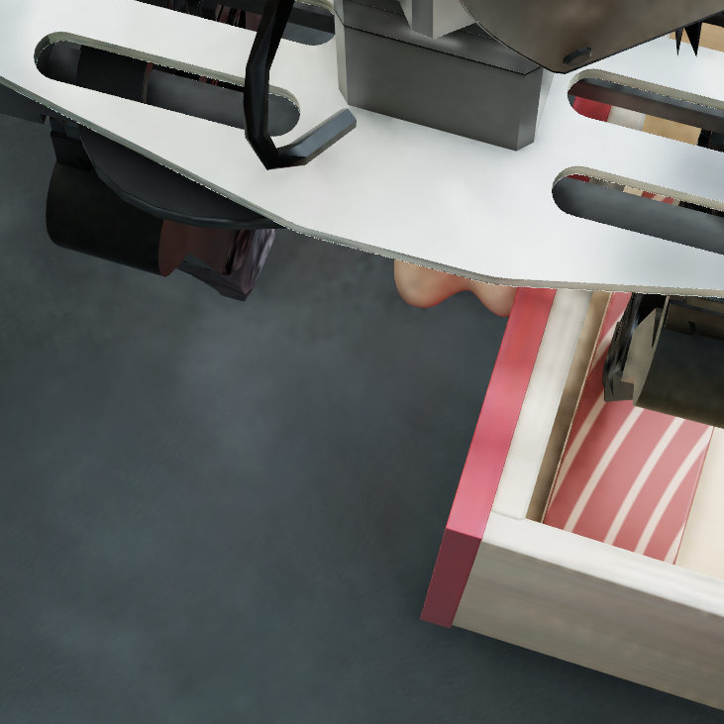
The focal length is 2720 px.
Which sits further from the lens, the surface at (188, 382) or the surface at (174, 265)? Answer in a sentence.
The farther one is the surface at (188, 382).
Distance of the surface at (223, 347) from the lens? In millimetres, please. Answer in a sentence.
It's 525 mm away.
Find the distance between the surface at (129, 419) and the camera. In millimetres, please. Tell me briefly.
Roughly 521 mm.
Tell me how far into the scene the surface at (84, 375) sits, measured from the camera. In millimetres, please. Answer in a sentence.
I'd estimate 523 mm.
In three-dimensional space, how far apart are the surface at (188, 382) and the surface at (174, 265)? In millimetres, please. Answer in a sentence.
My estimate is 85 mm.
